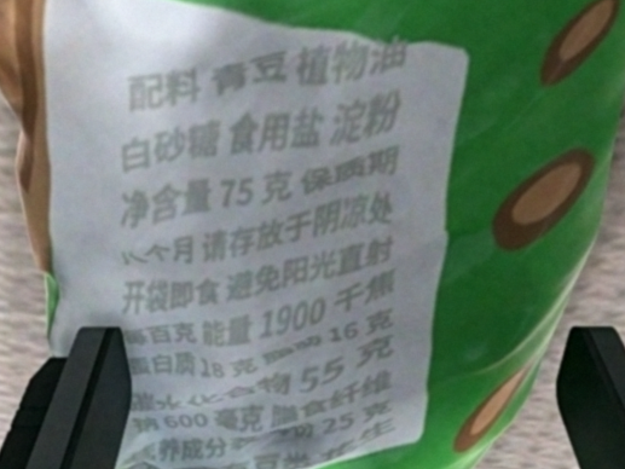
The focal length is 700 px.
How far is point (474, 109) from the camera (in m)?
0.118
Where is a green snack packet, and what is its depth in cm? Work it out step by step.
Location: (363, 186)
Edge pixels: (30, 241), (606, 186)
Span in pixels = √((606 - 30)² + (241 - 186)²) = 579 px
True span ≈ 10.9 cm
Distance = focal length × true span / span in pixels = 700 × 10.9 / 579 = 13.2 cm
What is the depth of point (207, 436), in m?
0.151
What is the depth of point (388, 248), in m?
0.128
